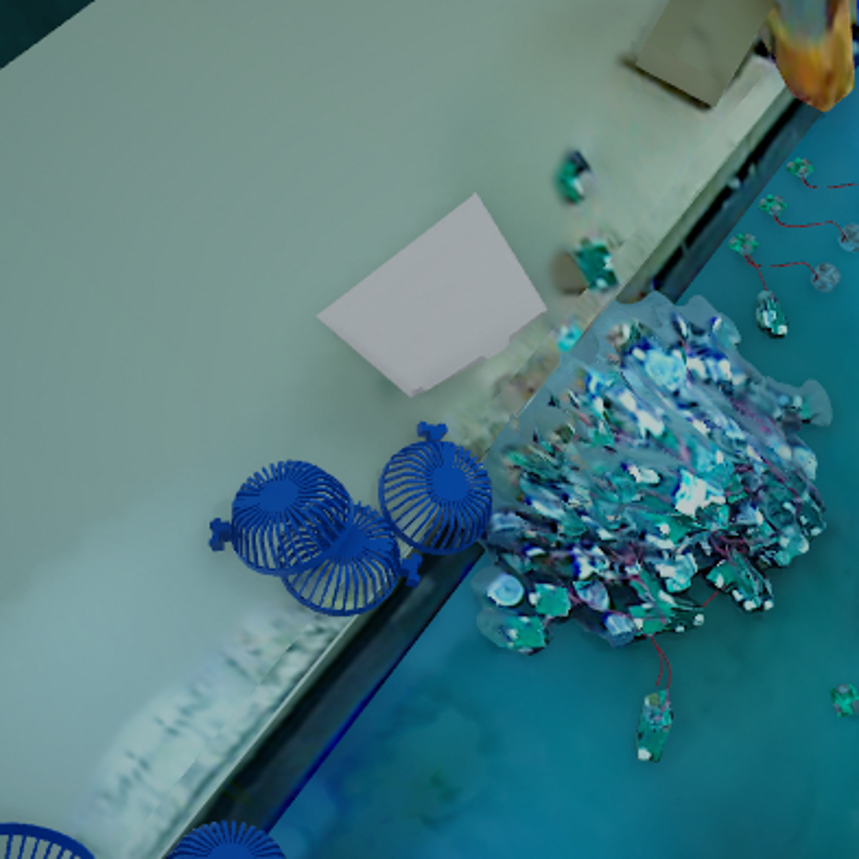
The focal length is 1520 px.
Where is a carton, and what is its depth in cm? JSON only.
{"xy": [685, 55], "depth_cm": 136.8}
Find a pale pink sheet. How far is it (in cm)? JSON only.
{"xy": [475, 315], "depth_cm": 119.2}
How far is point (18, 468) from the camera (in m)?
1.038
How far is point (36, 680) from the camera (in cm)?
96.7
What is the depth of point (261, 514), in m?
1.012
